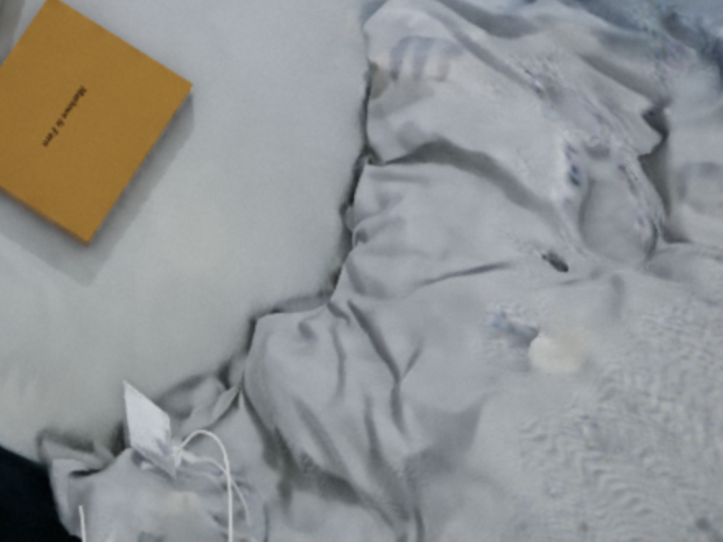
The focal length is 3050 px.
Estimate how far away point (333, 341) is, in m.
4.362
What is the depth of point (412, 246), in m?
4.364
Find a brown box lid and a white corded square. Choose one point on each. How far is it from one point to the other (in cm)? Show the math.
Brown box lid: at (61, 117), depth ≈ 449.3 cm
White corded square: at (152, 429), depth ≈ 438.6 cm
Gap across the image ≈ 46.9 cm
Depth gap = 449.3 − 438.6 = 10.7 cm
Total distance = √(gap across the image² + depth gap²) = √(46.9² + 10.7²) = 48.1 cm
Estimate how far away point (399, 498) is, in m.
4.201
